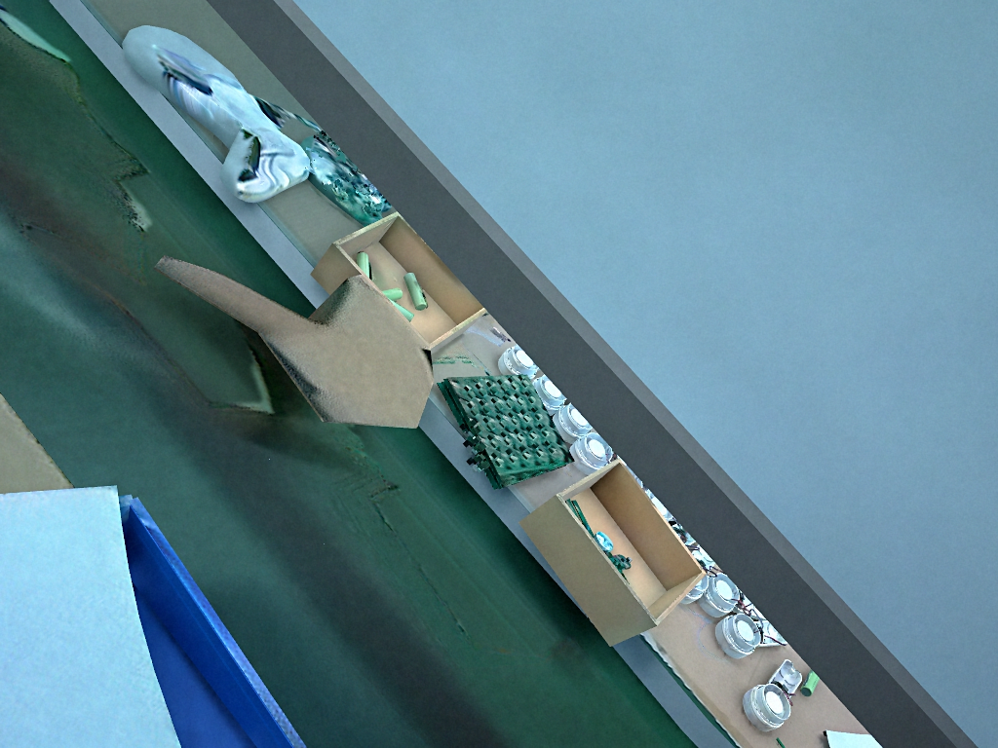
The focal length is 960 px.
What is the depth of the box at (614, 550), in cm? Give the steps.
Physical size ≈ 16.7 cm
Edge pixels: (568, 487), (664, 618)
Apparent size = √((664 - 568)² + (618 - 487)²) = 162 px
Depth = focal length × physical size / apparent size = 960 × 16.7 / 162 = 99.0 cm
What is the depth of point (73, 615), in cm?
64.2
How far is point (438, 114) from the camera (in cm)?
47.0
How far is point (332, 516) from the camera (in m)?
0.945
